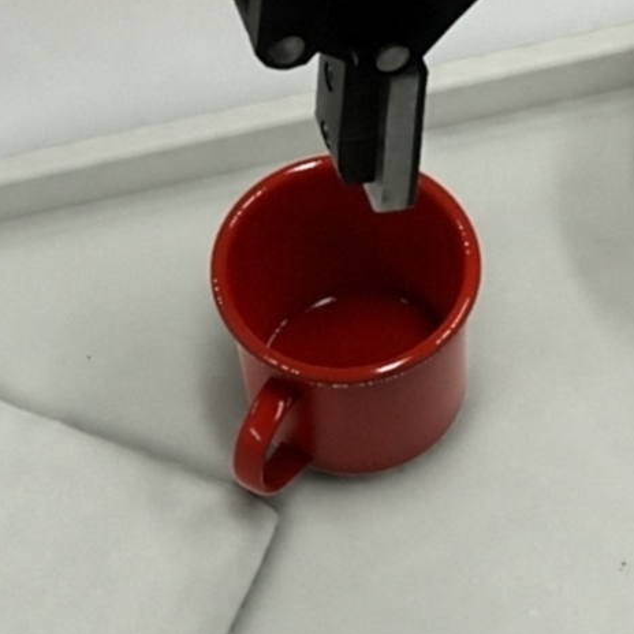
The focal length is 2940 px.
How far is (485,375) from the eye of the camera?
1068 millimetres

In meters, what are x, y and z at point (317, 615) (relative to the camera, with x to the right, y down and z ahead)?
(0.000, 0.104, 1.023)

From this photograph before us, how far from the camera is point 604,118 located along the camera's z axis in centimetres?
112.3

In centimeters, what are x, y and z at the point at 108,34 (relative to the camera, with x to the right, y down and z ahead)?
(-8.1, -11.0, 116.4)

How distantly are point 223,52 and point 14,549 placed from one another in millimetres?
232

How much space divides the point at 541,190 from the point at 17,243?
198mm

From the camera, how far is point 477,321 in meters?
1.080

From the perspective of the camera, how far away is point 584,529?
1.033m

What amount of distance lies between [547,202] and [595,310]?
51mm

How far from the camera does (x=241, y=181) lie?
1.117 m

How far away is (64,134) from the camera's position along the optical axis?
1141 mm

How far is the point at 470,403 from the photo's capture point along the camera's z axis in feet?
3.485

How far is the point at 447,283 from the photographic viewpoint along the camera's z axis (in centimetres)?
104.7
